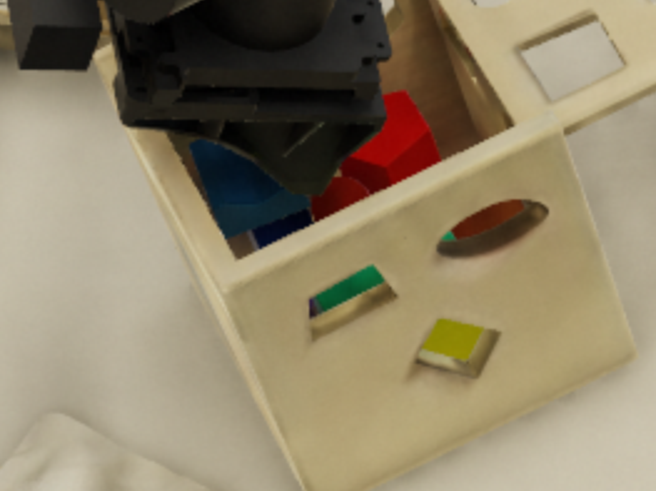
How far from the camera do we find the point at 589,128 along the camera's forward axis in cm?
201.0

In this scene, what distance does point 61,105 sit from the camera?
2090 mm

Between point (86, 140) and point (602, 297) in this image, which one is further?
point (86, 140)

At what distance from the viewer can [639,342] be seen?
1935 millimetres

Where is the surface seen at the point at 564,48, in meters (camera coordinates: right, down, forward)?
(0.097, -0.081, 2.040)

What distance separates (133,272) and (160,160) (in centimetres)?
16.7

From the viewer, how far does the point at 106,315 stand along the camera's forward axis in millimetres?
2011

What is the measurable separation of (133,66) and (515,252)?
16.4 cm

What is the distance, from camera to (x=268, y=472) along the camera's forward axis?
6.366ft

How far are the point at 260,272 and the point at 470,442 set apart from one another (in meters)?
0.150

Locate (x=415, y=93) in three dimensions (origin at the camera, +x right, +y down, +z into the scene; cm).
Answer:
(3.5, -6.0, 197.4)

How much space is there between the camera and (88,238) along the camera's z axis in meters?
2.040

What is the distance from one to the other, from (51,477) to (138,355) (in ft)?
0.252

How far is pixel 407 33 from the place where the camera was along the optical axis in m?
1.949

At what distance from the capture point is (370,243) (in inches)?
71.89
